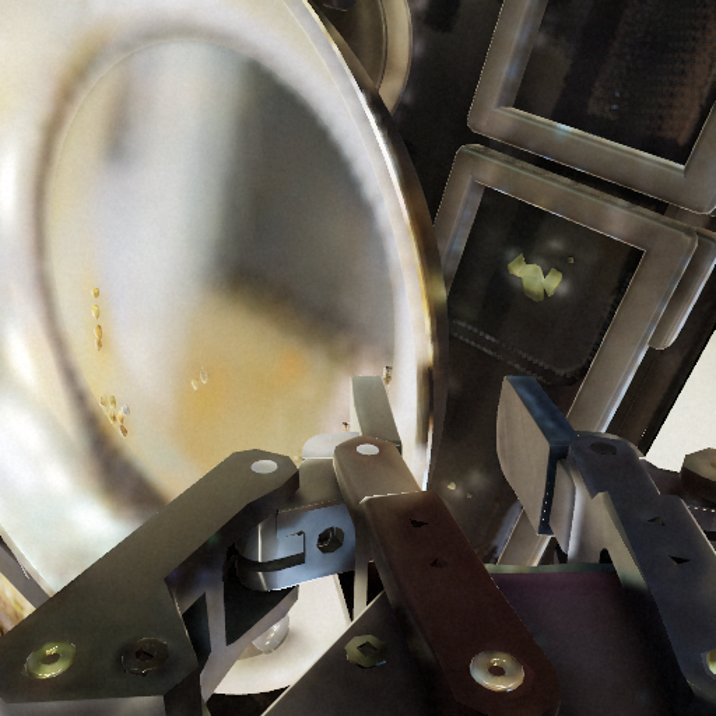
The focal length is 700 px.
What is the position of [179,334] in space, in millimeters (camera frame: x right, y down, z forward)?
(-72, -9, 285)

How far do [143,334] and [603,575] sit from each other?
0.790 ft

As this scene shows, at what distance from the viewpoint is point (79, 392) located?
33.6cm

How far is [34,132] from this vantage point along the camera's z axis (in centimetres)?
29.8

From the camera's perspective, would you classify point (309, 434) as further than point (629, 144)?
Yes

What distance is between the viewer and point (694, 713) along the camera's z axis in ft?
0.23

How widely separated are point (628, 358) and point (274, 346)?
0.12 metres

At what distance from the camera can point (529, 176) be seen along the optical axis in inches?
7.46

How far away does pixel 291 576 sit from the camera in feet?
0.40

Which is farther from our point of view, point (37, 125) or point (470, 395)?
point (37, 125)

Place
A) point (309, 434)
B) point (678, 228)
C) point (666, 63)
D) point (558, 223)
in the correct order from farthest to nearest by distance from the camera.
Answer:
point (309, 434) > point (558, 223) > point (666, 63) > point (678, 228)

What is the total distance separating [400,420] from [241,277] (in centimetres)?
8.0

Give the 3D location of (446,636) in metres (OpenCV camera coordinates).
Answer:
(0.010, 0.030, 0.076)

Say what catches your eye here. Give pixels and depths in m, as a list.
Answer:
- stove grate (669,304): 0.181 m

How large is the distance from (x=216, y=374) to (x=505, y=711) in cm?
22.5

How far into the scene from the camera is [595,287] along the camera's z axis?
0.739 ft

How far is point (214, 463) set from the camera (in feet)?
0.96

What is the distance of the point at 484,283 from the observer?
247 mm
